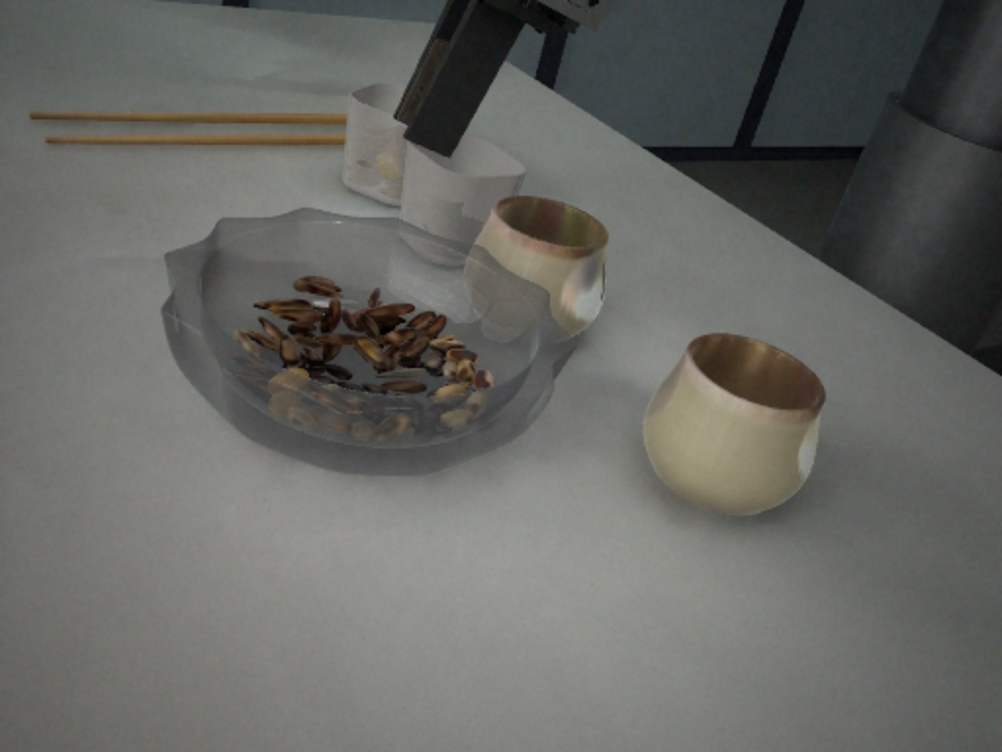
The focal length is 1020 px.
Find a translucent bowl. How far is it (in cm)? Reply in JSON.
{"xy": [408, 253], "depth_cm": 52.5}
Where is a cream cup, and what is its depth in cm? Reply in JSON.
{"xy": [766, 435], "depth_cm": 44.2}
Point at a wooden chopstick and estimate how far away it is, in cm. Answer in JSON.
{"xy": [216, 118], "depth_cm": 72.8}
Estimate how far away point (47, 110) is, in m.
0.681
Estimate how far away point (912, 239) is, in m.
0.817
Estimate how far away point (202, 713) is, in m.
0.317
